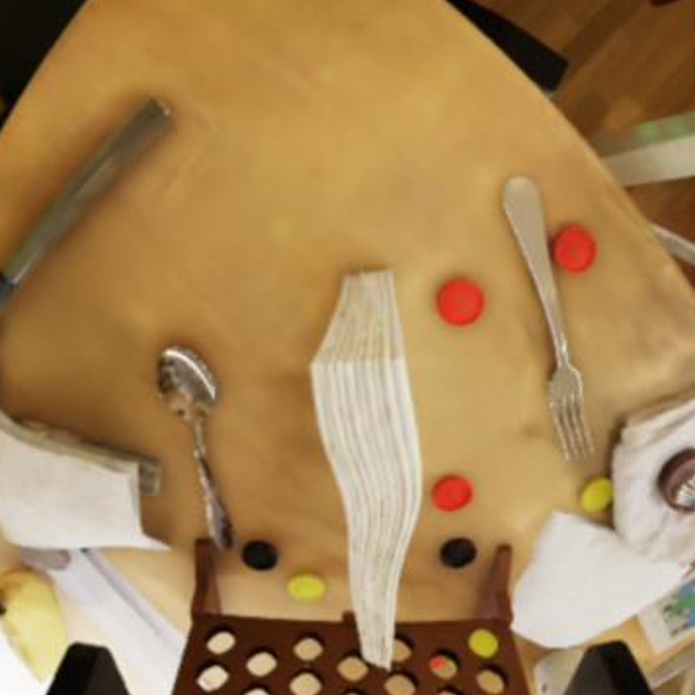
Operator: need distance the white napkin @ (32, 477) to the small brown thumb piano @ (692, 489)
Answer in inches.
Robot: The distance is about 20.7 in.
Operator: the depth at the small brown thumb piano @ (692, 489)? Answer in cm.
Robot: It's about 34.9 cm away.
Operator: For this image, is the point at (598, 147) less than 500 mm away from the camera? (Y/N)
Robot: Y
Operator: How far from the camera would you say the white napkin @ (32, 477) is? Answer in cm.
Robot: Somewhere near 31.5 cm.
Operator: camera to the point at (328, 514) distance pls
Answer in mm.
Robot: Roughly 387 mm.
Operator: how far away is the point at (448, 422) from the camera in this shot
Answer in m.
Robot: Somewhere near 0.360 m.
